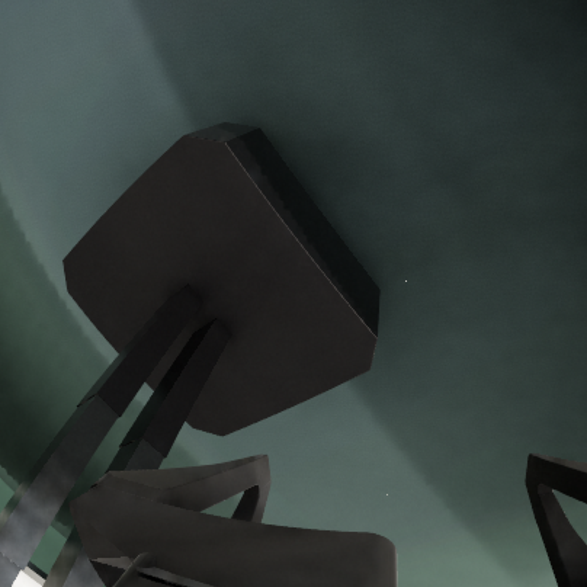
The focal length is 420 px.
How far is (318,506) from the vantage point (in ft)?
5.367

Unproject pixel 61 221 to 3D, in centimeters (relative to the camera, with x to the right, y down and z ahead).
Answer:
(-75.6, -19.0, 121.5)

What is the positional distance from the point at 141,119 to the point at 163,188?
34.7 cm

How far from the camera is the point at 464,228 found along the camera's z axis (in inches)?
37.20

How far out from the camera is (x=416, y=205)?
944mm

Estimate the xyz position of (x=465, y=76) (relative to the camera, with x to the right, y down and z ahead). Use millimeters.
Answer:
(365, -472, 772)

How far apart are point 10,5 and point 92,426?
1.265 meters

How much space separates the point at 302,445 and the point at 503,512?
0.925 m

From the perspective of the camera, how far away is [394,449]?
1370 millimetres

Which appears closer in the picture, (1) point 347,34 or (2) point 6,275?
(1) point 347,34

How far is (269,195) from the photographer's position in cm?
76.7

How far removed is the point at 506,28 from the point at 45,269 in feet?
5.143

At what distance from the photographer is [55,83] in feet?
3.287

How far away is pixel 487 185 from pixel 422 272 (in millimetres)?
275

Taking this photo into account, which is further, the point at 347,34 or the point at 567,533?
the point at 347,34

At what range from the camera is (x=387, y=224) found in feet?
3.226

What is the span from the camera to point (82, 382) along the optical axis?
1.576m

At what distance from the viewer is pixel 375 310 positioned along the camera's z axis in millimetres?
921

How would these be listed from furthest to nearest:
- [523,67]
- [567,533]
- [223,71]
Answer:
[223,71]
[523,67]
[567,533]

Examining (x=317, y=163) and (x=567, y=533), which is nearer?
(x=567, y=533)

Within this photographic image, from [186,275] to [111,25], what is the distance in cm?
69.4

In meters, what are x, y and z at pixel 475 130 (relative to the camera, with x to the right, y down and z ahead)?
(0.403, -0.363, 0.825)

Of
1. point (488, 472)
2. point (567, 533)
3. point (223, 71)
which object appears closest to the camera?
point (567, 533)
